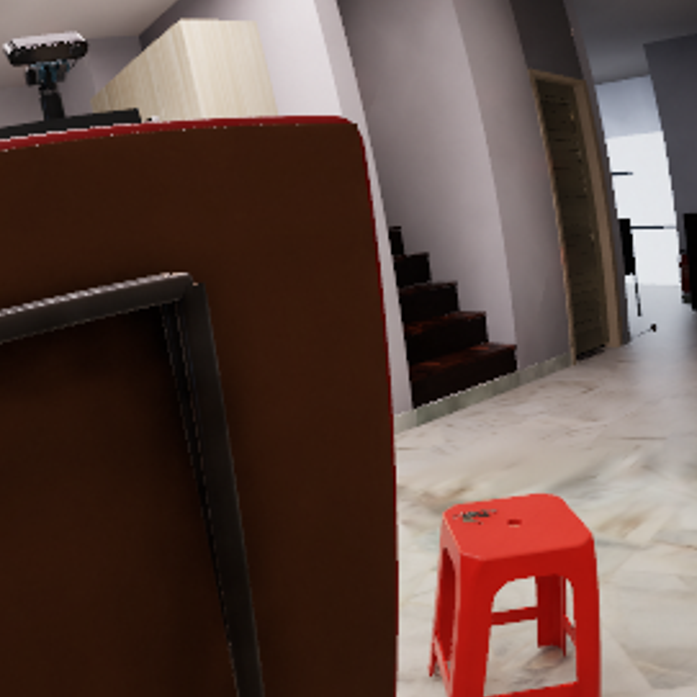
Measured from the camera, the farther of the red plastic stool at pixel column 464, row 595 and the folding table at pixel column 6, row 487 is the red plastic stool.
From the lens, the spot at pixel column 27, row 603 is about 377 mm away.
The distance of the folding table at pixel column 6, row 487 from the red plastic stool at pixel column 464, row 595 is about 1037 mm.
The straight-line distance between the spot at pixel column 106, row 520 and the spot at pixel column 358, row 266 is 278 mm.
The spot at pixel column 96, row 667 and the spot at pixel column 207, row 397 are 211 mm apart.
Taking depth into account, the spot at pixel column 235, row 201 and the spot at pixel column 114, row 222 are 92 mm apart.
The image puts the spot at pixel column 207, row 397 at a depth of 410 mm.
